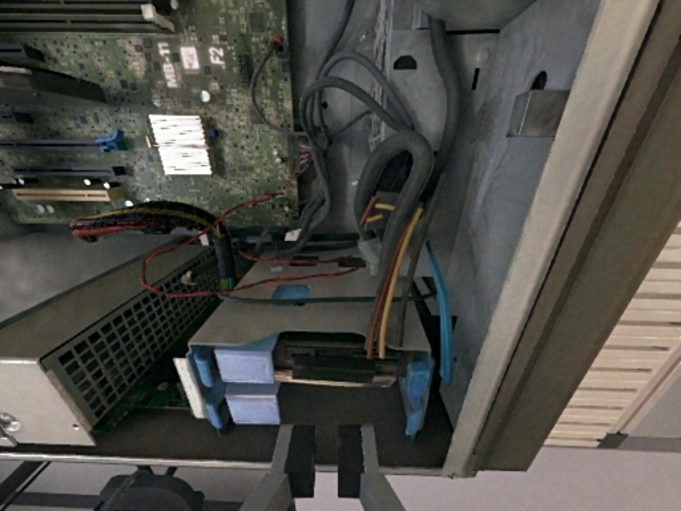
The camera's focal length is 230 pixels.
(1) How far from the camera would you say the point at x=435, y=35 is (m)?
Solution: 0.095 m
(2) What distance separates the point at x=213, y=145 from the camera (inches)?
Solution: 7.7 in
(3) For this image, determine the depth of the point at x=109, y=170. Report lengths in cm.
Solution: 20.3 cm
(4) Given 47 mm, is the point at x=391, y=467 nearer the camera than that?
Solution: no
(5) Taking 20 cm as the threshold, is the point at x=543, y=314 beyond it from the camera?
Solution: no
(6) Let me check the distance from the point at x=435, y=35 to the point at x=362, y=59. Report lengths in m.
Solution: 0.032 m
